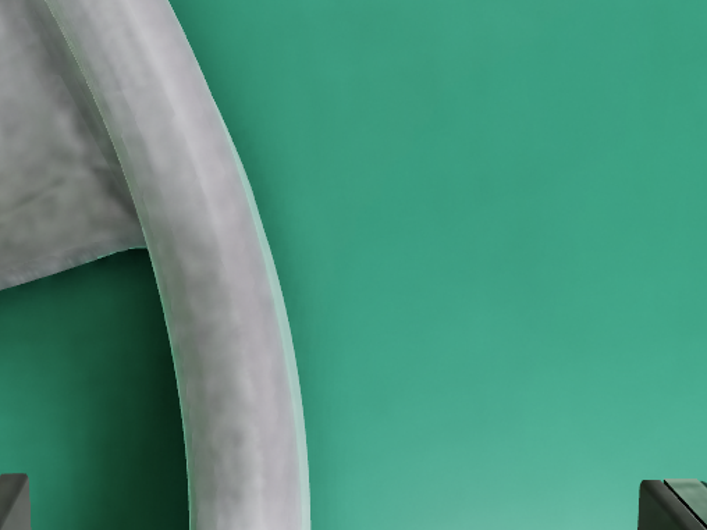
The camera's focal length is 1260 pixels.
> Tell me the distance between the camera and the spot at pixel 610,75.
The depth is 186 mm.
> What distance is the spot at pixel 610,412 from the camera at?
It's about 184 mm away.
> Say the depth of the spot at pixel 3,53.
173 mm, roughly.
